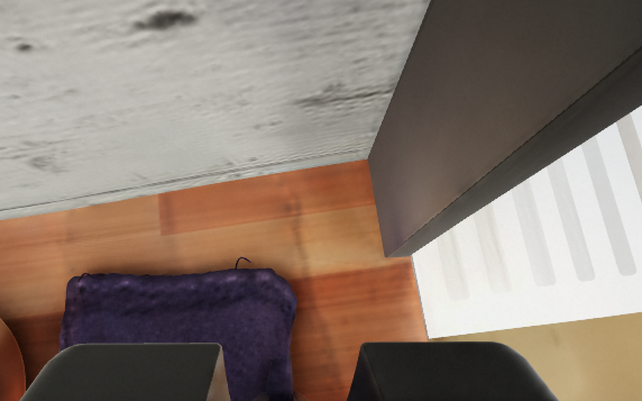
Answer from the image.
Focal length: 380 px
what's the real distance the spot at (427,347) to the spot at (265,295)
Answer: I'd say 12 cm.
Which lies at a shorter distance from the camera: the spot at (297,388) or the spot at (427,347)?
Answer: Should be the spot at (427,347).
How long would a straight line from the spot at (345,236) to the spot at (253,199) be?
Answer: About 5 cm apart.
